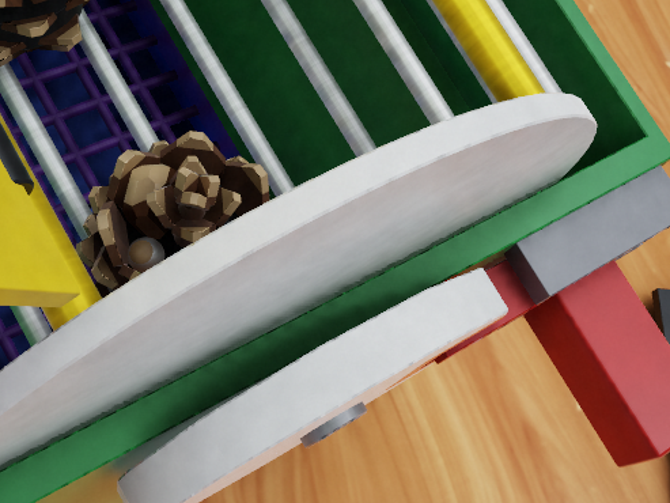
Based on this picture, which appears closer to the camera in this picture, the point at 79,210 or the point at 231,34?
the point at 79,210

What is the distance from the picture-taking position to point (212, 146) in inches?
7.03

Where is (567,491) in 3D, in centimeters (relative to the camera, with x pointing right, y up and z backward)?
(7.7, -8.0, -29.6)

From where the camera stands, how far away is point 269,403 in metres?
0.12

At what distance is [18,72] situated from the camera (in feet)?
0.93

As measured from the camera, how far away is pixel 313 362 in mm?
116

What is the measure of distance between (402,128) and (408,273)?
85 mm

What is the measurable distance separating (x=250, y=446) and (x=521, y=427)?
0.20m

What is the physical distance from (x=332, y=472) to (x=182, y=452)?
0.16 m

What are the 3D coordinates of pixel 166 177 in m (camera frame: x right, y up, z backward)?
(-0.032, 0.014, -0.173)

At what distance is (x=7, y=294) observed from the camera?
0.263 ft

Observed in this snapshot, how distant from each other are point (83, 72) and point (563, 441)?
0.636 feet

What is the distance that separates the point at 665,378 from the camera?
16.0cm

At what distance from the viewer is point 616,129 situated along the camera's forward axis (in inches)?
6.99

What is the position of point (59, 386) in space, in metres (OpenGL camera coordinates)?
(-0.030, -0.015, -0.100)

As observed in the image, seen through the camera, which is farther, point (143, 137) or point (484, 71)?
point (143, 137)

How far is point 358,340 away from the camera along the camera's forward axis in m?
0.12

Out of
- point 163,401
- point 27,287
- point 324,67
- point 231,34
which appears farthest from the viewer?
point 231,34

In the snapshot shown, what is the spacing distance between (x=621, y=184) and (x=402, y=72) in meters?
0.05

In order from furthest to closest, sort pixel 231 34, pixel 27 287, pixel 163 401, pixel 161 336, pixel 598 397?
pixel 231 34
pixel 598 397
pixel 163 401
pixel 161 336
pixel 27 287

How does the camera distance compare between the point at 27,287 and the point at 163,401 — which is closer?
the point at 27,287

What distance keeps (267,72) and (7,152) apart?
0.15m

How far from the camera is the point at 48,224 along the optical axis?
0.10m
